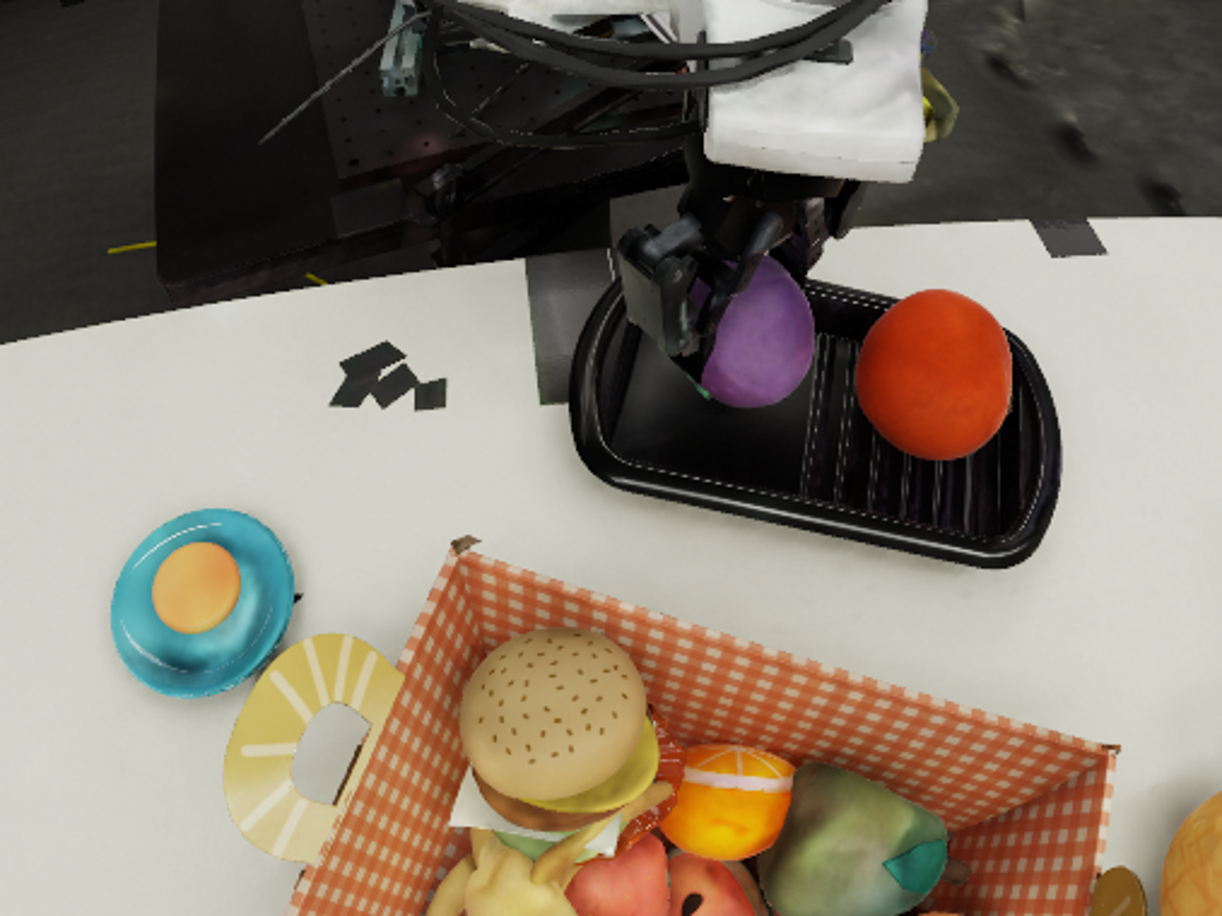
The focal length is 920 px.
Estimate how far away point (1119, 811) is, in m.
0.362
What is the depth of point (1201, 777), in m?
0.366
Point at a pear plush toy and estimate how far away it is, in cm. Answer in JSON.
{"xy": [852, 820], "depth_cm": 30.2}
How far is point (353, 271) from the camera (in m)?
1.557
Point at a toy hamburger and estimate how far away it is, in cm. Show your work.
Position in the image: (553, 734)
Opposite edges: (460, 713), (645, 713)
Size in the image = 645 - 460 = 185 px
Physical size ≈ 6.4 cm
Distance = focal length × physical size / size in the image = 920 × 6.4 / 185 = 31.8 cm
